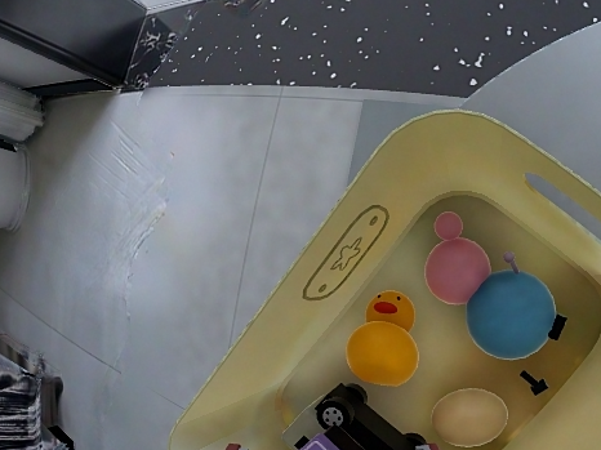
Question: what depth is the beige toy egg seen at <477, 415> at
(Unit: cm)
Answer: around 17.8 centimeters

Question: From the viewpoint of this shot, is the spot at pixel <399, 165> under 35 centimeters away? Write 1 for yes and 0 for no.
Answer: 1

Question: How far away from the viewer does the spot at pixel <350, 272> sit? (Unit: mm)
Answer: around 206 millimeters

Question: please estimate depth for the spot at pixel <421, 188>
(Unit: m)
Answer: around 0.202 meters

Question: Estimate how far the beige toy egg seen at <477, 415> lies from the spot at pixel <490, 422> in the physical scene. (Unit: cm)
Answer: around 0.9 centimeters

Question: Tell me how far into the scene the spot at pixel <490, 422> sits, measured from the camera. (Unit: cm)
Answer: around 17.5 centimeters

